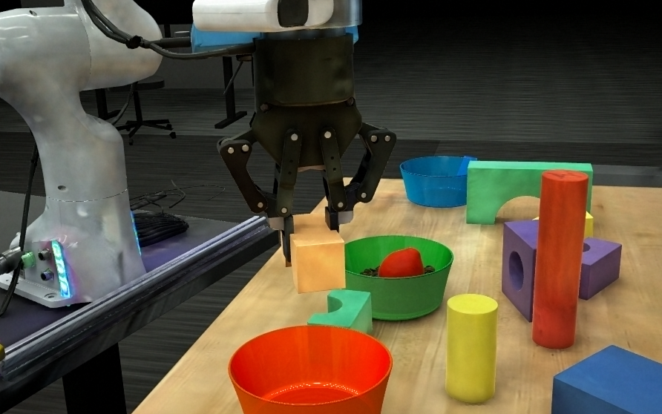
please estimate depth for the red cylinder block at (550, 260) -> 64.2 cm.
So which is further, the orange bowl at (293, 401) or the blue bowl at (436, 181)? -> The blue bowl.
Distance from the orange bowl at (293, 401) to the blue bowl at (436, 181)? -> 52.1 cm.
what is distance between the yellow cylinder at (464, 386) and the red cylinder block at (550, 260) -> 13.7 cm.
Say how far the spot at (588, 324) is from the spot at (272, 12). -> 42.8 cm.
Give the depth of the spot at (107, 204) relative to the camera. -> 102.2 cm.
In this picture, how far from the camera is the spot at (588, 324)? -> 70.9 cm.
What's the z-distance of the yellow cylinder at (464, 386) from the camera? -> 58.3 cm.
